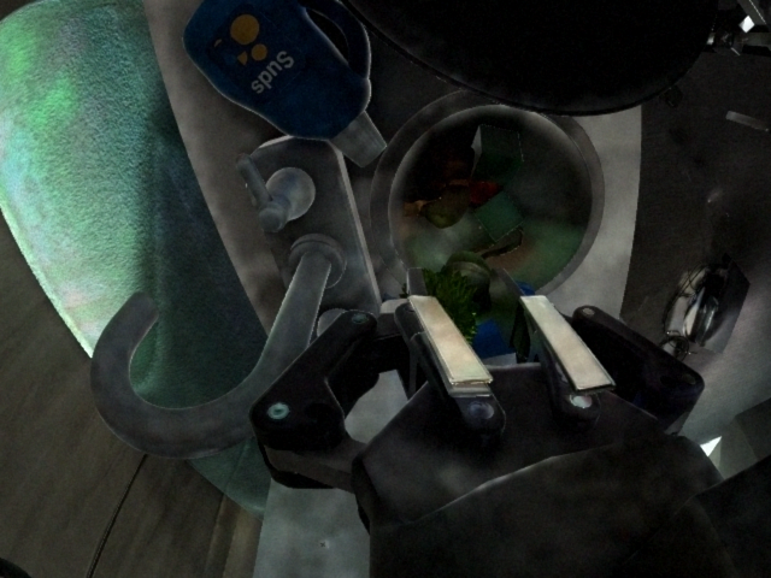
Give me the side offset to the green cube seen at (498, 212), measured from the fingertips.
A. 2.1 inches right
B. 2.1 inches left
A
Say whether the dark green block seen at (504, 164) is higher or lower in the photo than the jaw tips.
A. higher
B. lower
A
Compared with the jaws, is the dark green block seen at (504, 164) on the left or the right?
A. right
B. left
A
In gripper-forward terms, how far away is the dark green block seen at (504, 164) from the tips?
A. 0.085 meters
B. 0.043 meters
A
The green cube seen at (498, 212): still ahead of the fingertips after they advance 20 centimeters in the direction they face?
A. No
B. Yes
A
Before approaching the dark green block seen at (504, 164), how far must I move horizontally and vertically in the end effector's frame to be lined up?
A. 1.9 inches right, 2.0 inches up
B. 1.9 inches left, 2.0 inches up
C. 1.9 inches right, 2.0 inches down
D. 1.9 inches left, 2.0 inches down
A
